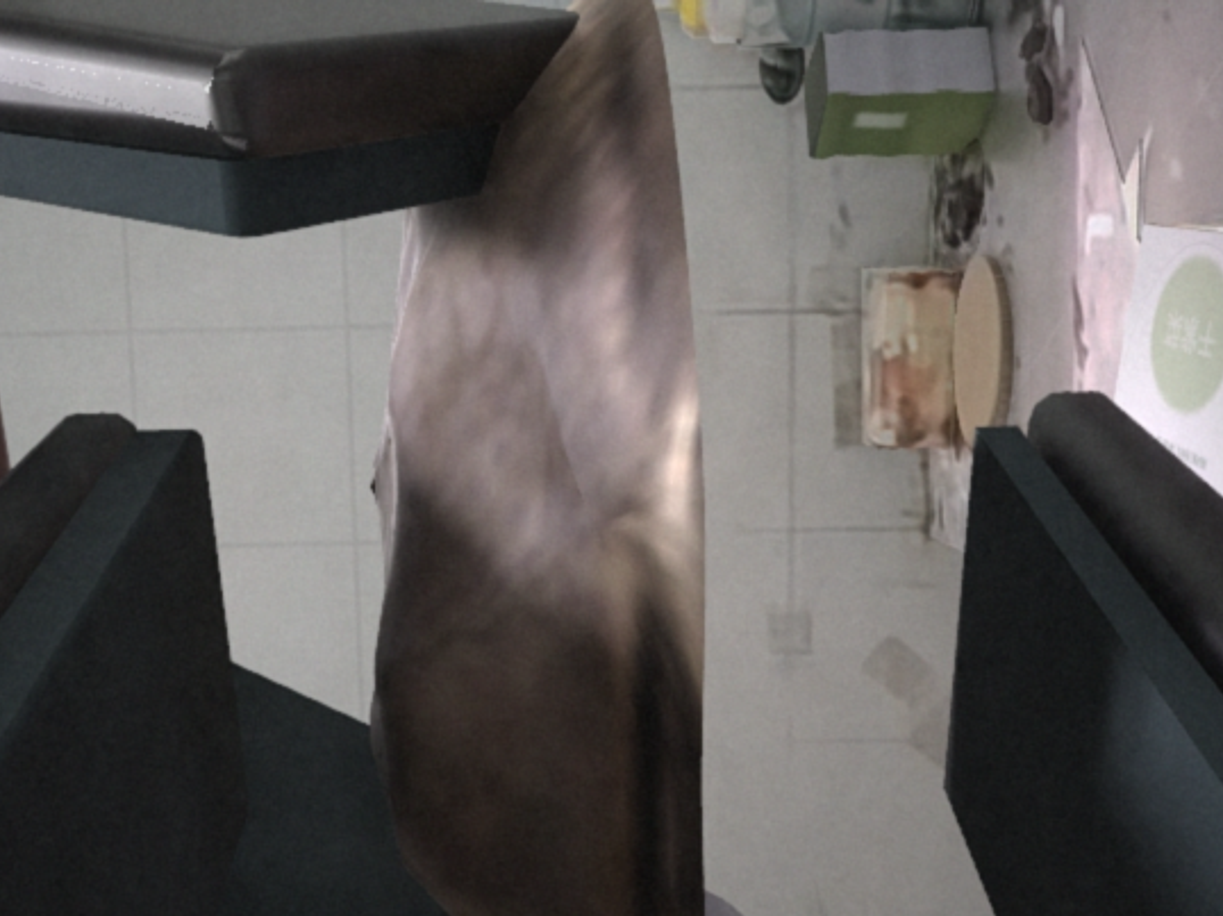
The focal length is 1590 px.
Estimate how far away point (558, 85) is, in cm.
6.7
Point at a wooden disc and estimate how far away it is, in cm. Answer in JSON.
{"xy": [978, 364], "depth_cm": 123.8}
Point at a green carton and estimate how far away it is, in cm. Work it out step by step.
Position in the image: (867, 103)
Endpoints: (804, 95), (993, 90)
Size in the image = sqrt((993 - 804)^2 + (95 - 90)^2) = 189 px
True size ≈ 14.9 cm
Distance = focal length * true size / size in the image = 1590 * 14.9 / 189 = 125.3 cm
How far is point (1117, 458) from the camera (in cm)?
6.7
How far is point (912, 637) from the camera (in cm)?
149.2
